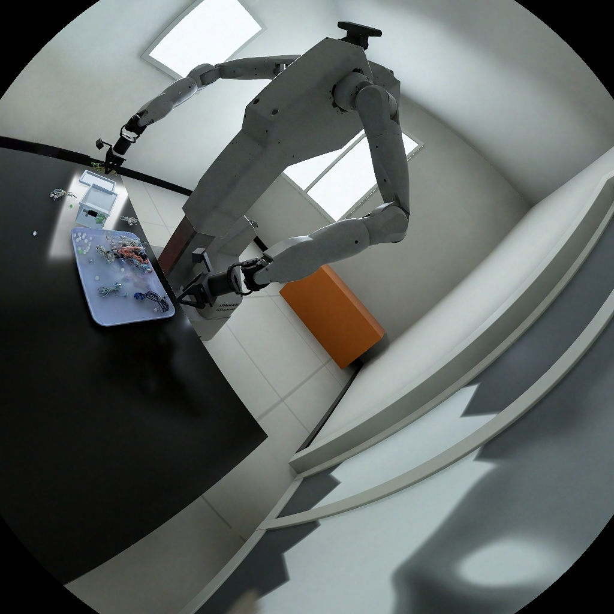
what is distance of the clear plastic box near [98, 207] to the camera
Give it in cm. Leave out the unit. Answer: 65.8
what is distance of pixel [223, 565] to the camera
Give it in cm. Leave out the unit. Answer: 52.2
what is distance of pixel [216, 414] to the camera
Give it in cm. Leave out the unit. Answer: 55.6
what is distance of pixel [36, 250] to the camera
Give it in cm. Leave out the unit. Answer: 37.5
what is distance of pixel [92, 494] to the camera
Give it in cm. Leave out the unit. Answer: 22.3
